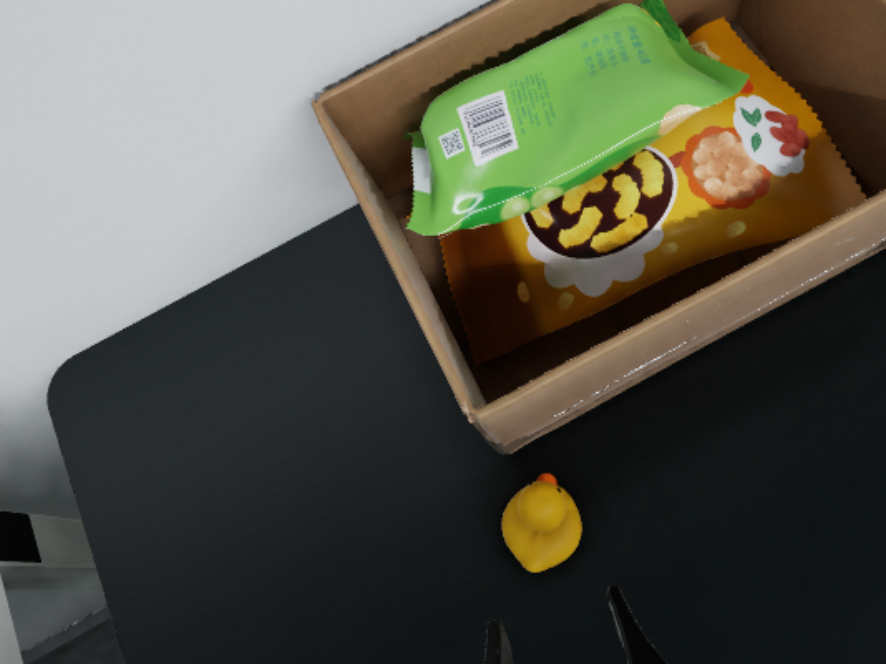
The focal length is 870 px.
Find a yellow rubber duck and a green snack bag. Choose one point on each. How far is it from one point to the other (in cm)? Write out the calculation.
Yellow rubber duck: pixel (548, 522), depth ≈ 49.6 cm
Green snack bag: pixel (540, 120), depth ≈ 50.1 cm
Offset across the image ≈ 23.0 cm
Depth offset = 50.1 - 49.6 = 0.5 cm
Distance = sqrt(offset across the image^2 + depth offset^2) = sqrt(23.0^2 + 0.5^2) = 23.0 cm
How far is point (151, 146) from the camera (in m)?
0.478
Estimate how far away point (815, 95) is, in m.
0.587
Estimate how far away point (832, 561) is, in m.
0.502
